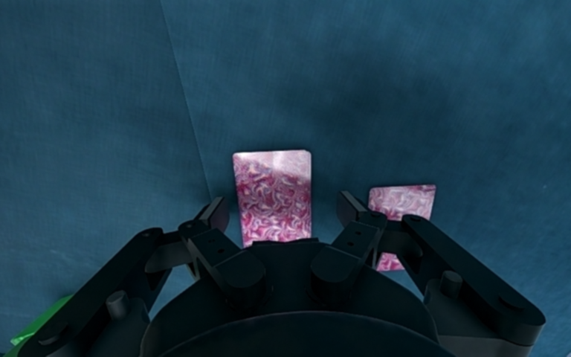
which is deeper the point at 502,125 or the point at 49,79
The point at 502,125
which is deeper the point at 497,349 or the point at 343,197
The point at 343,197
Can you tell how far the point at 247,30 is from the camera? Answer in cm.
Approximately 12.2 cm
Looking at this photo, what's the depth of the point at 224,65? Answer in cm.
Approximately 12.8 cm
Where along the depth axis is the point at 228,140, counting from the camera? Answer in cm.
Approximately 14.2 cm
